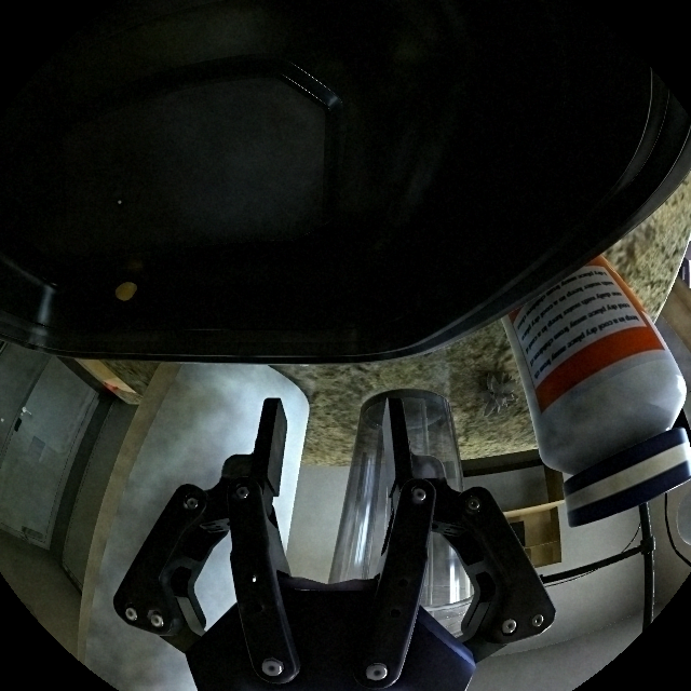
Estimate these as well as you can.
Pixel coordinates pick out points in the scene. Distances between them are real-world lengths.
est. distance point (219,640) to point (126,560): 76 mm
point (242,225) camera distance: 85 mm
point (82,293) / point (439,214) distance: 180 mm
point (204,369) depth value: 154 mm
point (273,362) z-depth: 125 mm
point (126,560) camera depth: 76 mm
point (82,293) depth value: 111 mm
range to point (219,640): 43 mm
